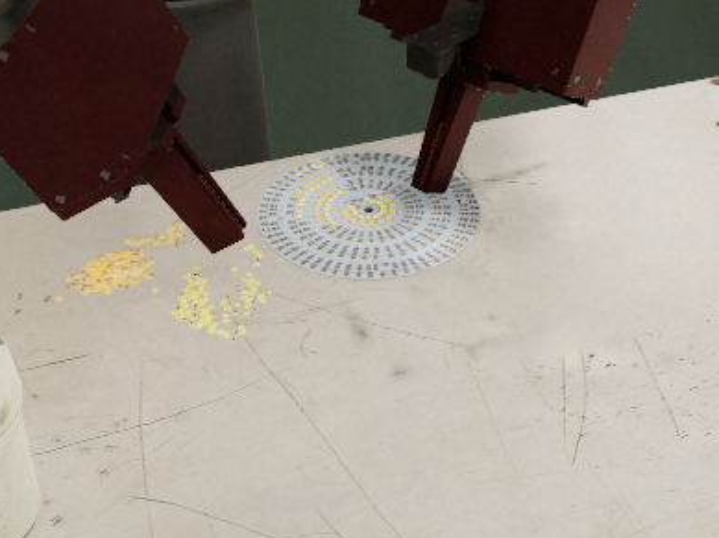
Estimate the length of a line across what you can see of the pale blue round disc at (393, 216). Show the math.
Real size: about 13.9 cm
Opposite edges: (256, 216), (480, 216)
Apparent size = 480 - 256 = 224 px
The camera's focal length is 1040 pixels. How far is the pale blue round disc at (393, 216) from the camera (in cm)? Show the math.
Depth = focal length * real size / apparent size = 1040 * 13.9 / 224 = 64.5 cm
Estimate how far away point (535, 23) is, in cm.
58.4
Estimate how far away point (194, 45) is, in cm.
99.4
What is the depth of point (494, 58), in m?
0.602
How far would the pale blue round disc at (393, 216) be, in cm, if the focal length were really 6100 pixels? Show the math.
Depth = focal length * real size / apparent size = 6100 * 13.9 / 224 = 378.5 cm
